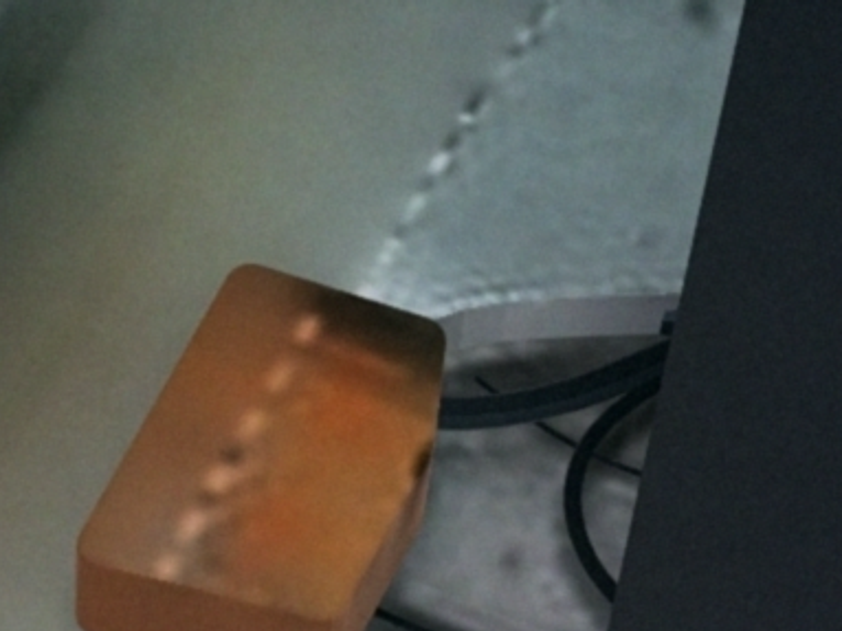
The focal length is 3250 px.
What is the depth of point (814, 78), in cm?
73.4
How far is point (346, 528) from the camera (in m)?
0.901
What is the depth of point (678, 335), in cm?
82.1
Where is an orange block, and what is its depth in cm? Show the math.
Pixel: (179, 537)
Endpoints: (147, 415), (404, 556)
Size in pixels = √((404 − 147)² + (556 − 415)²) = 293 px
True size ≈ 8.4 cm
Distance from the camera = focal length × true size ÷ size in pixels = 3250 × 8.4 ÷ 293 = 93.2 cm
